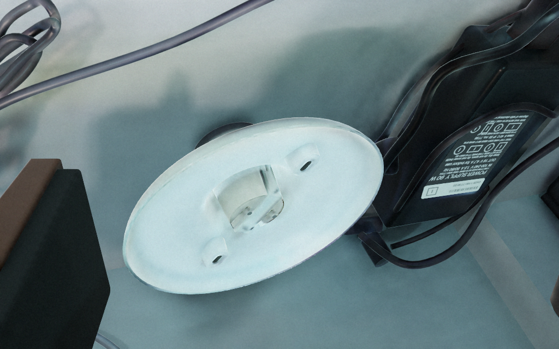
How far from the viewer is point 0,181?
280mm

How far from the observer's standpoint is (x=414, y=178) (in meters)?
0.358

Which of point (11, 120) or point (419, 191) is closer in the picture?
point (11, 120)

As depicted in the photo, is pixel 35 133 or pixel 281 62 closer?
pixel 35 133

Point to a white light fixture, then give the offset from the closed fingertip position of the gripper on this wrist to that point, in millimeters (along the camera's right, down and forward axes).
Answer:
(323, 176), offset (16, -8, 225)

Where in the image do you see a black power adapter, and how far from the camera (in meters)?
[434, 156], 0.341 meters

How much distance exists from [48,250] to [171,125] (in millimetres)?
231

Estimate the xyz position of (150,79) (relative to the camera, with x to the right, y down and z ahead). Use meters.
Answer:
(-0.061, -0.045, 0.266)

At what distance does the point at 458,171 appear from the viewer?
37.7cm

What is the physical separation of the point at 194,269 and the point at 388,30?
0.574ft

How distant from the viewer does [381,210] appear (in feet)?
1.335

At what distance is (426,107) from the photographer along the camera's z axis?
30.6cm

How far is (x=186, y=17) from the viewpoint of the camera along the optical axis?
24.6 centimetres

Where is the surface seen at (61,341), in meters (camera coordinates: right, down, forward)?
(-0.028, 0.021, 0.072)

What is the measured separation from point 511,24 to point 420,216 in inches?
5.75

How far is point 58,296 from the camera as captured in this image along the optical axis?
0.071 meters

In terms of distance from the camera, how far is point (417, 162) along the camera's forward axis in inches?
14.48

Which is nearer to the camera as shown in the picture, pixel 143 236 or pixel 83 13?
pixel 83 13

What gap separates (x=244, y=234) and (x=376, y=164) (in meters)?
0.088
